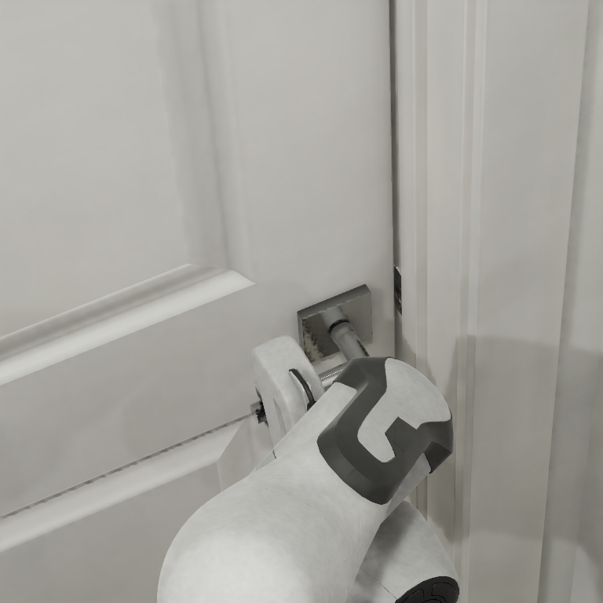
distance point (261, 95) to point (57, 202) (feet):
0.6
point (220, 510) depth from viewpoint (feet):
3.8
closer to viewer point (318, 556) vs point (534, 161):
point (318, 556)
